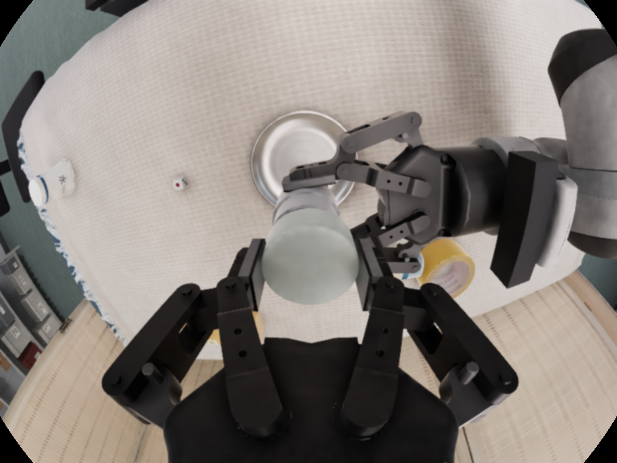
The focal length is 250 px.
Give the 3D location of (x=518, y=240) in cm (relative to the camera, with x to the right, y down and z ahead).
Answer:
(13.3, 0.6, 11.7)

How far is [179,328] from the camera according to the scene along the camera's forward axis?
3.10 inches

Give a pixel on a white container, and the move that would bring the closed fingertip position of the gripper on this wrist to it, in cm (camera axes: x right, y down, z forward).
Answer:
(55, 176), offset (-44.4, -11.0, 12.3)

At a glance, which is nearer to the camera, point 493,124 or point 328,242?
point 328,242

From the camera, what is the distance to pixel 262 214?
1.146 ft

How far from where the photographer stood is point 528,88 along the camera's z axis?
0.240 metres

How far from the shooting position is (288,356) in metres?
0.069

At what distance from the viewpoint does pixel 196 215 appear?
0.349m

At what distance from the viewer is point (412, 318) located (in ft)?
0.311

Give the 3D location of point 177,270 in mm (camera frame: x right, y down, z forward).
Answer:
(-234, 70, 399)

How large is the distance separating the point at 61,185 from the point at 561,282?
1.259 meters

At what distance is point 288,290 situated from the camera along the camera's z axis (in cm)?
13.4

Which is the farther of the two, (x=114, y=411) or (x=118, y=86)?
(x=114, y=411)

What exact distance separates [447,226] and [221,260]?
33.2cm

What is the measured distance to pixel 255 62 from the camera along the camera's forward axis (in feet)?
0.827

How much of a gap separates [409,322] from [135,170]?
40.3 centimetres

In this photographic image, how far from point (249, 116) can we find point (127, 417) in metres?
0.943
